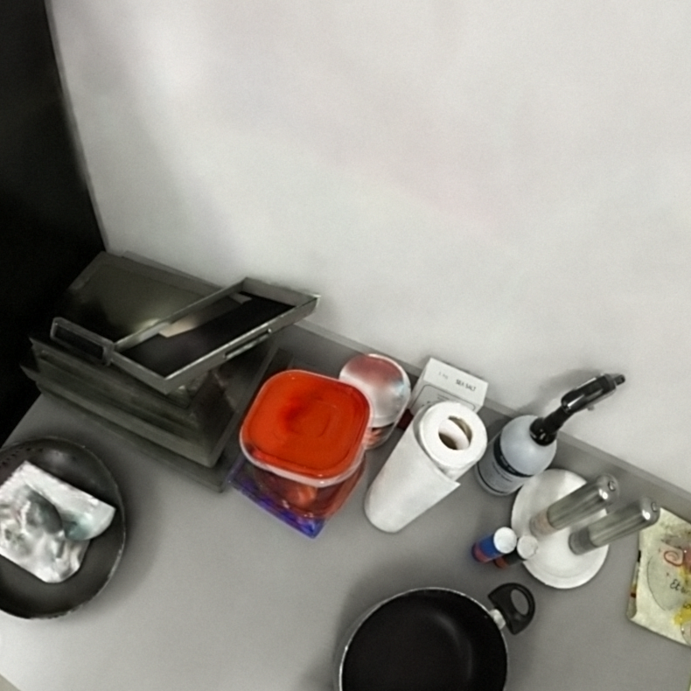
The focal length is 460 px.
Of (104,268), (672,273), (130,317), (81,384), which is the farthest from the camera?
(104,268)

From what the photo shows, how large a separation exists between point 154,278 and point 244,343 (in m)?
0.250

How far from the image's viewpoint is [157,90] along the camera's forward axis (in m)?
0.539

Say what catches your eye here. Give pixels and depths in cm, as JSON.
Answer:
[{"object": "white paper towel roll", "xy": [430, 474], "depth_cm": 51.5}, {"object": "black pot", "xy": [406, 687], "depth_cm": 56.8}]

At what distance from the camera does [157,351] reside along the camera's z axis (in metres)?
0.665

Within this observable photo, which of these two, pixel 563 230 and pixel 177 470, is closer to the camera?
pixel 563 230

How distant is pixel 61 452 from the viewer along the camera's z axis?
0.667 meters

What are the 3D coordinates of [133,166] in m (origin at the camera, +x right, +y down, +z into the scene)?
(-0.340, -0.300, 0.667)

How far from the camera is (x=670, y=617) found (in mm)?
667

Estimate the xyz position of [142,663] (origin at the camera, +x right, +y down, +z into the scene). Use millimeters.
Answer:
(-284, 472, 522)

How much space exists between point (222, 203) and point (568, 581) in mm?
859

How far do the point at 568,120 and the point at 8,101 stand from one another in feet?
2.302

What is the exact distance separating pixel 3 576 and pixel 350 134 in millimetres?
835

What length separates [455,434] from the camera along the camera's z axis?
1.849 feet

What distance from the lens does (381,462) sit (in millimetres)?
787

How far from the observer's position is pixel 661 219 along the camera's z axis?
431 millimetres

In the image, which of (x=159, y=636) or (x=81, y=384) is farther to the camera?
(x=81, y=384)

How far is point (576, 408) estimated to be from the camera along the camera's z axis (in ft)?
1.907
